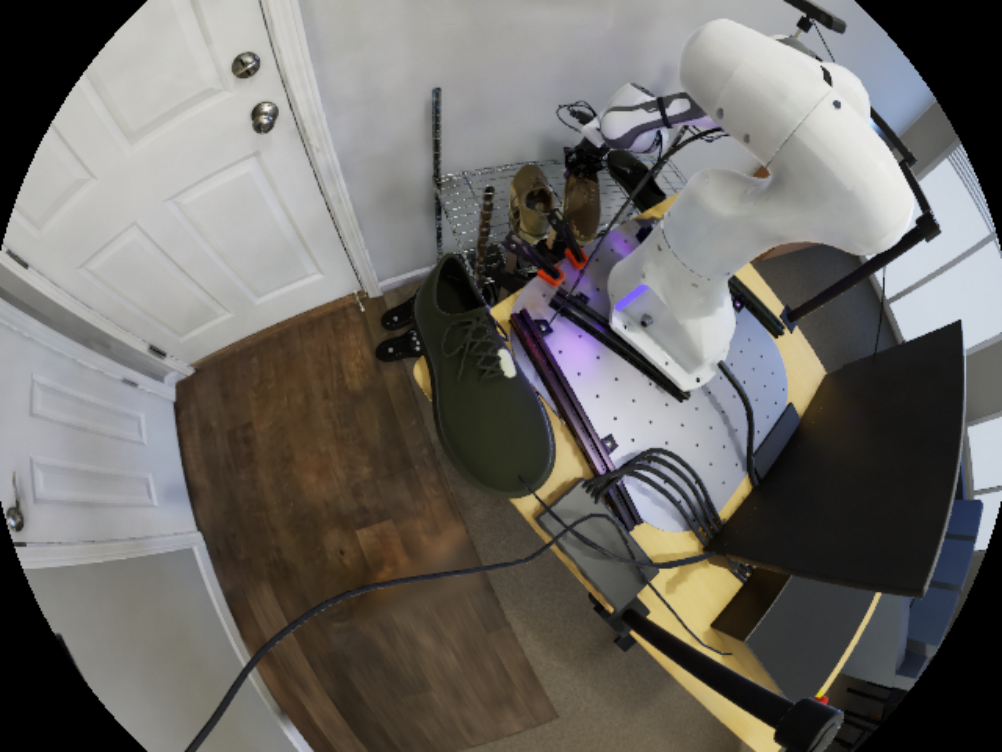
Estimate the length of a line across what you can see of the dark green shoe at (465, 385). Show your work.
Real size ≈ 11.6 cm
Edges: (432, 402), (515, 360)
Size in the image = √((515 − 432)² + (402 − 360)²) = 93 px
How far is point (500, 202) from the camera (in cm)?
119.3
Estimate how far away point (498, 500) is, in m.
1.250
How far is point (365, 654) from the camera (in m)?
1.015
